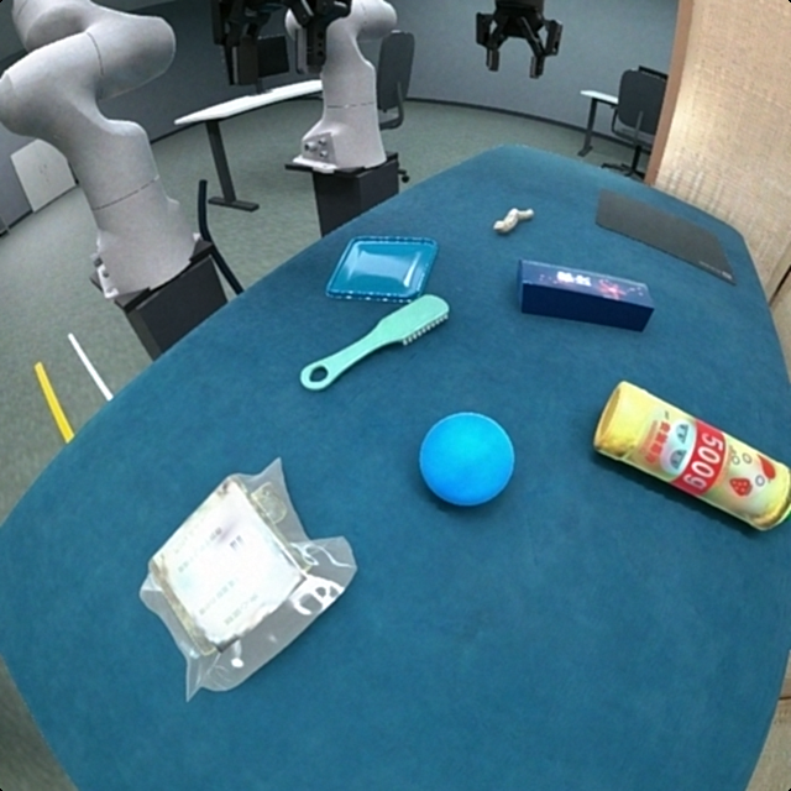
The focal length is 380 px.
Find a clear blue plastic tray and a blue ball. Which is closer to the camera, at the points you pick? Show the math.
Clear blue plastic tray: pixel (394, 278), depth ≈ 43.8 cm
Blue ball: pixel (451, 449), depth ≈ 23.2 cm
Compare the depths: 23.2 < 43.8
Answer: blue ball
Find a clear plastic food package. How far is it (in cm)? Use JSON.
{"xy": [230, 571], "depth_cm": 20.1}
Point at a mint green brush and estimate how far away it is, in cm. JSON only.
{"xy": [406, 318], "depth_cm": 37.5}
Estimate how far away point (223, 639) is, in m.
0.174
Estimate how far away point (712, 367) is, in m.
0.348
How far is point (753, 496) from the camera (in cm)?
20.1
